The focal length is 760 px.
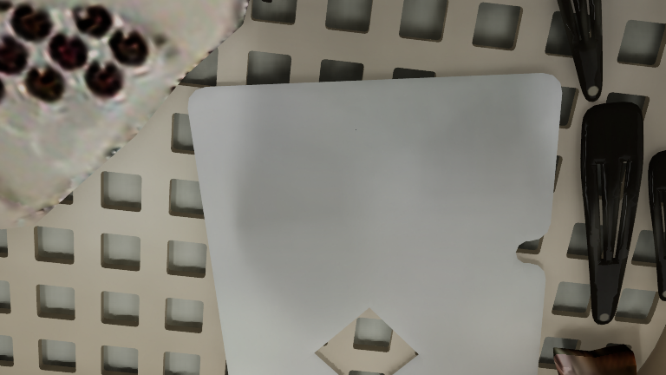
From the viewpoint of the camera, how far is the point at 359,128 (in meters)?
0.149

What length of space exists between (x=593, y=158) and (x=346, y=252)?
0.175 feet

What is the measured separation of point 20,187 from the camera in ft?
0.506

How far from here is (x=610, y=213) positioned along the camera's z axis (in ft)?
0.507

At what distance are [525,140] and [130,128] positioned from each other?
0.256 ft

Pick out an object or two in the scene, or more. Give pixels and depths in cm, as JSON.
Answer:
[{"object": "black snap clips", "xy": [614, 127], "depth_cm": 14.9}, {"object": "white card", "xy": [393, 184], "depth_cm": 15.4}]

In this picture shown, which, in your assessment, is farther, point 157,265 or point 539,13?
point 157,265

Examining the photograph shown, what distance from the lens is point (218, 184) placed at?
0.154m

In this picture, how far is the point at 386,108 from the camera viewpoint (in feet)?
0.484

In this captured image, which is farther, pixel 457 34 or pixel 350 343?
pixel 350 343

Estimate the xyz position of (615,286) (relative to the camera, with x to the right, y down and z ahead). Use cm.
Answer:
(6.0, 2.1, 16.1)

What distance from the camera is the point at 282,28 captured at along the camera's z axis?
14.4 cm

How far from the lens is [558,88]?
0.479 ft

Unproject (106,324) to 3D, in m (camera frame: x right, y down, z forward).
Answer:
(-0.050, 0.030, 0.169)

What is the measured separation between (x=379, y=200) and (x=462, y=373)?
0.047 meters

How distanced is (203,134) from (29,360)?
7.0 centimetres

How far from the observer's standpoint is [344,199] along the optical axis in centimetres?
15.5
